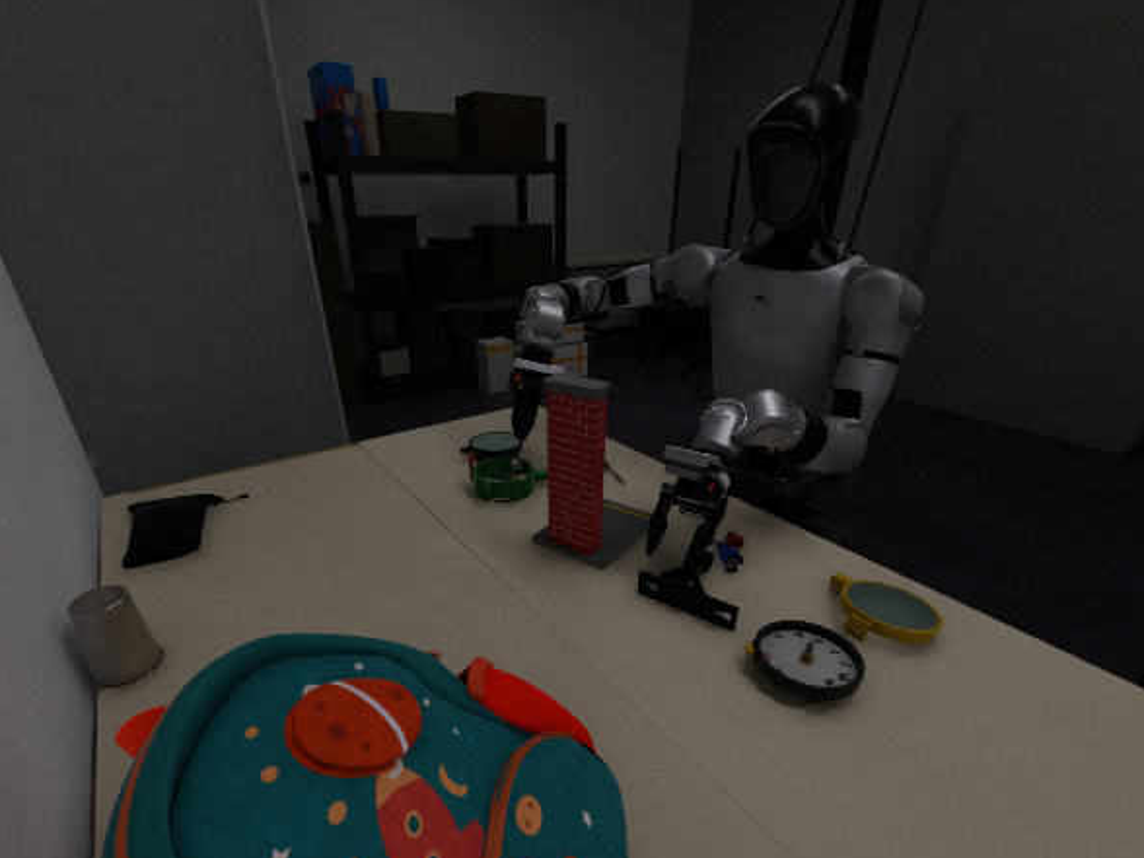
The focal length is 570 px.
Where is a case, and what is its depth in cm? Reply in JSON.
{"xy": [526, 487], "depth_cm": 87.2}
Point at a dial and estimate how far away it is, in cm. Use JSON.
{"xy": [816, 664], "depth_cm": 54.2}
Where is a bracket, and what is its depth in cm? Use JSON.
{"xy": [676, 594], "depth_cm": 63.2}
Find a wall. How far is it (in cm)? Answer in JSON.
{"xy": [580, 471], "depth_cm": 67.2}
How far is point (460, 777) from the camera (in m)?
0.330
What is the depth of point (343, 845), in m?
0.265
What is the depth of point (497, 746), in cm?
36.8
